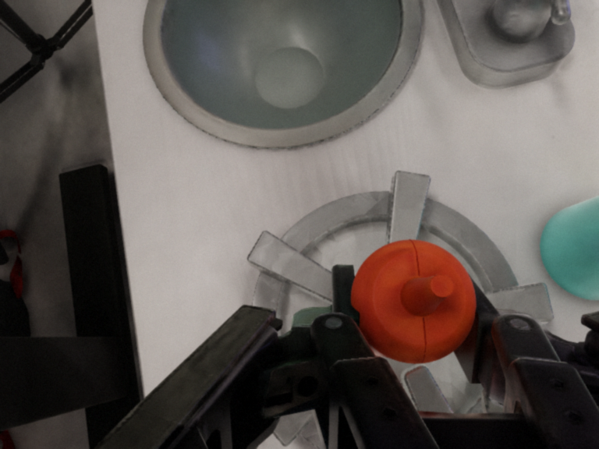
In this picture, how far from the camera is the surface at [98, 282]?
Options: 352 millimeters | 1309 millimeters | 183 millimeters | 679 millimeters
679 millimeters

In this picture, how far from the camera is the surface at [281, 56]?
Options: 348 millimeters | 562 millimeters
348 millimeters

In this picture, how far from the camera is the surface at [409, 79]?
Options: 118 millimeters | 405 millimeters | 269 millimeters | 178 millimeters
269 millimeters

